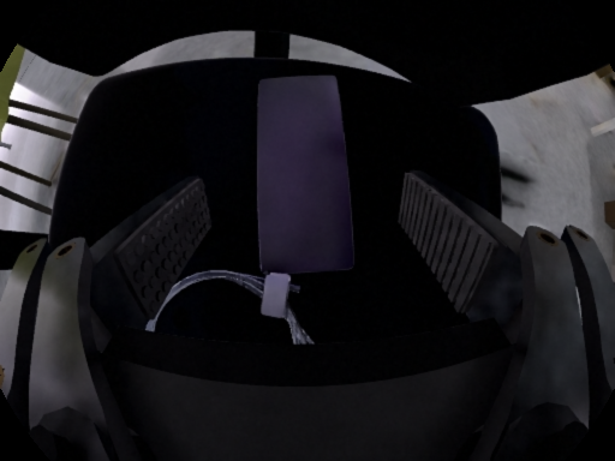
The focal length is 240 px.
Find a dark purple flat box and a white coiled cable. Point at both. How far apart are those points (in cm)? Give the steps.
Dark purple flat box: pixel (303, 162), depth ≈ 15.6 cm
White coiled cable: pixel (273, 291), depth ≈ 14.7 cm
Difference in the image plane ≈ 8.6 cm
Depth difference = 15.6 - 14.7 = 0.9 cm
Total distance = √(difference in the image plane² + depth difference²) = √(8.6² + 0.9²) = 8.6 cm
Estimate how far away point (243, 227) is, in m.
0.166
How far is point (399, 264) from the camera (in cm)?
16.5
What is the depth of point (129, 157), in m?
0.168
